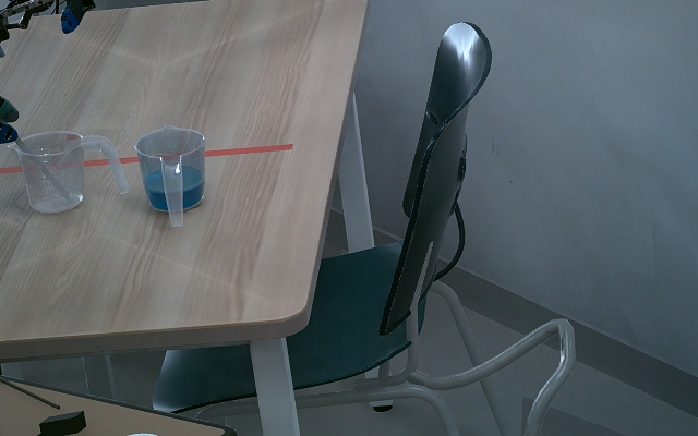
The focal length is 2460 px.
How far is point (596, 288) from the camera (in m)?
4.200
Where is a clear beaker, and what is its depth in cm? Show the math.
Position in the image: (172, 153)
Endpoints: (141, 175), (204, 176)
Span in pixels = √((204 - 141)² + (176 - 175)²) = 63 px
True span ≈ 8.2 cm
Depth = focal length × true span / span in pixels = 2460 × 8.2 / 63 = 320.2 cm
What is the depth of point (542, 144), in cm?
418.9
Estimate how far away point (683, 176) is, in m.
3.899
